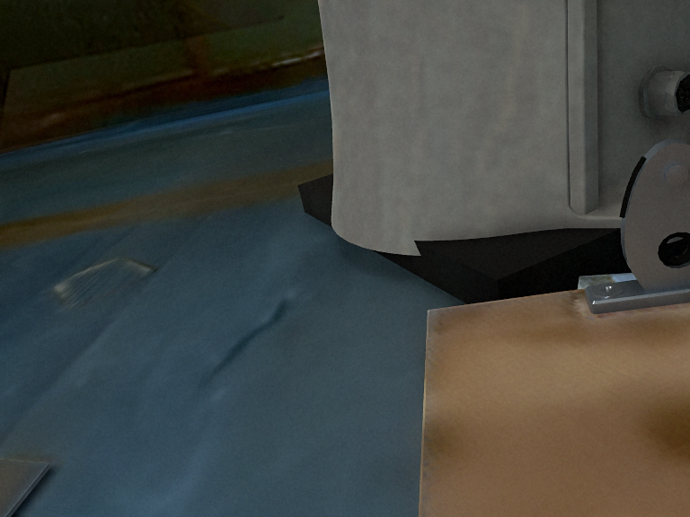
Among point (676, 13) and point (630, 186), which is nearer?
point (630, 186)

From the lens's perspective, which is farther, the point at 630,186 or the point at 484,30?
the point at 484,30

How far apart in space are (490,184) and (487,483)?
0.423ft

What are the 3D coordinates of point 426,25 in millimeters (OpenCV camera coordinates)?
(26, -73, 215)

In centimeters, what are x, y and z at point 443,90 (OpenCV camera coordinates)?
(3.2, -5.4, 21.9)

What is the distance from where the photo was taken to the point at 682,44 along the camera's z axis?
23.0 cm

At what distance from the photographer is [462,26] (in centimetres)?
21.1

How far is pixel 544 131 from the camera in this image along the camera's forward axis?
0.690ft

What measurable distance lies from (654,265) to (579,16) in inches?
3.43

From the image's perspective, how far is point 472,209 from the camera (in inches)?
8.87

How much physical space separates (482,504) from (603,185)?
14.6 cm

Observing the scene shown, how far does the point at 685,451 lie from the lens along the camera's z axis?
0.349ft

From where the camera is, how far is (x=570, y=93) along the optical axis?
8.05 inches

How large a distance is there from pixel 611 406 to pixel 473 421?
0.024 metres

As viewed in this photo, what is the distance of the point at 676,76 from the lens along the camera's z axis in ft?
0.706

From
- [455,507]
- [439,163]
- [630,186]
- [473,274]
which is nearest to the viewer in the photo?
[455,507]

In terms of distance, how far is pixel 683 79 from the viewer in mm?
221

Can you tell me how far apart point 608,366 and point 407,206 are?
0.116 m

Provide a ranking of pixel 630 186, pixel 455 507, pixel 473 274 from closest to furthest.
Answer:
pixel 455 507 < pixel 630 186 < pixel 473 274

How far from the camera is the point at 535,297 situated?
16.4 cm

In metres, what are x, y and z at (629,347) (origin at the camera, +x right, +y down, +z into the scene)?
(0.056, 0.018, 0.136)

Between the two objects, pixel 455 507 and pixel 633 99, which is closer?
pixel 455 507
